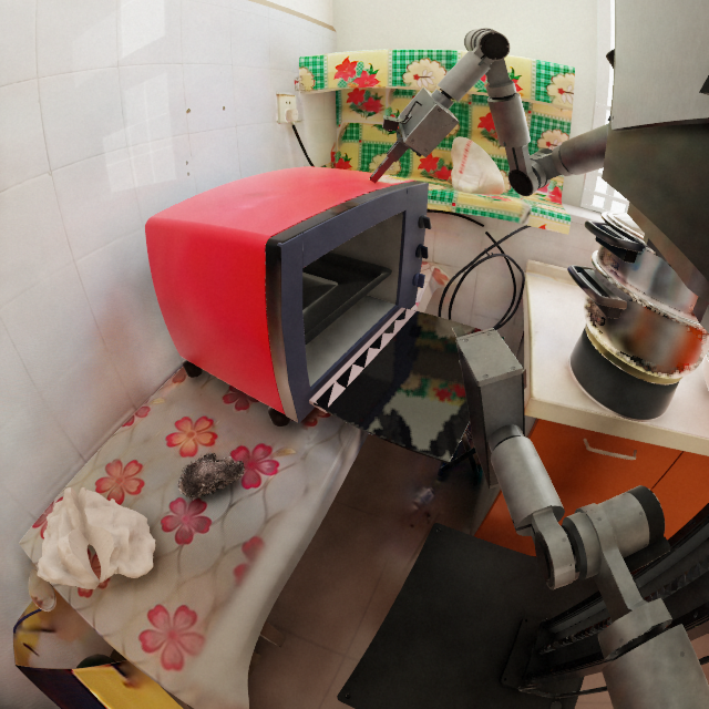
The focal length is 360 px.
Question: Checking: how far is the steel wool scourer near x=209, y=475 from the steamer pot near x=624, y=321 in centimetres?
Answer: They're about 66.6 centimetres apart.

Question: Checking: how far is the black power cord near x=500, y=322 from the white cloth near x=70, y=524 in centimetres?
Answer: They're about 114.7 centimetres apart.

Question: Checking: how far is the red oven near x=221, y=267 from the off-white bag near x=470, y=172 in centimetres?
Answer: They're about 75.6 centimetres apart.

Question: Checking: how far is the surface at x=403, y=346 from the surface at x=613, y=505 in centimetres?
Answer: They're about 47.0 centimetres apart.

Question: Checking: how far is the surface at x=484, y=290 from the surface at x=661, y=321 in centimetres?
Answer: They're about 73.6 centimetres apart.

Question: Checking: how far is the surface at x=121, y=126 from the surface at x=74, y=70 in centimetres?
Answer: They're about 14.1 centimetres apart.

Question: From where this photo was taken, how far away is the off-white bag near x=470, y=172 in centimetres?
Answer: Close to 86.5 centimetres.

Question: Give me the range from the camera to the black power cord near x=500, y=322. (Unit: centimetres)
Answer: Approximately 105.5 centimetres.

